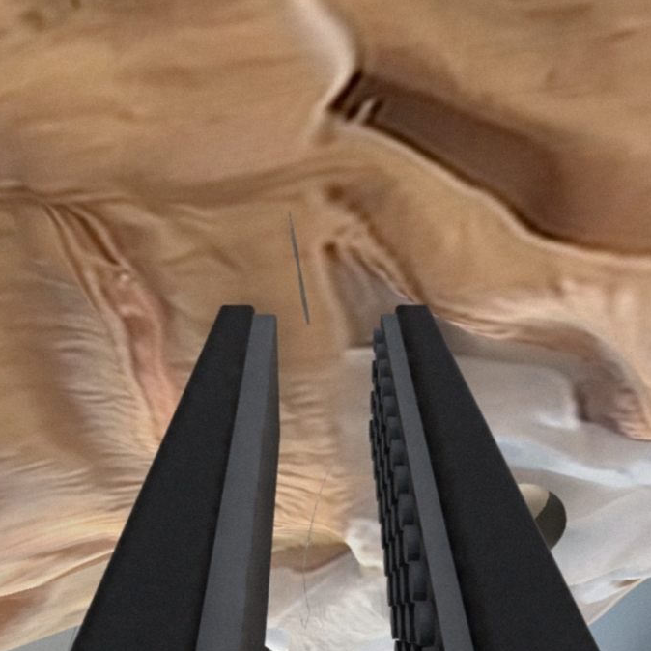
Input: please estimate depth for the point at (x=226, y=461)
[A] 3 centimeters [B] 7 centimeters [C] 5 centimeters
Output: B
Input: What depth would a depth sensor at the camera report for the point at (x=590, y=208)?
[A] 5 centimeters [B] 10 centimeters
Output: B
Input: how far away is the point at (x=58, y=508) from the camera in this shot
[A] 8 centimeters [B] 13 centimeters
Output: B
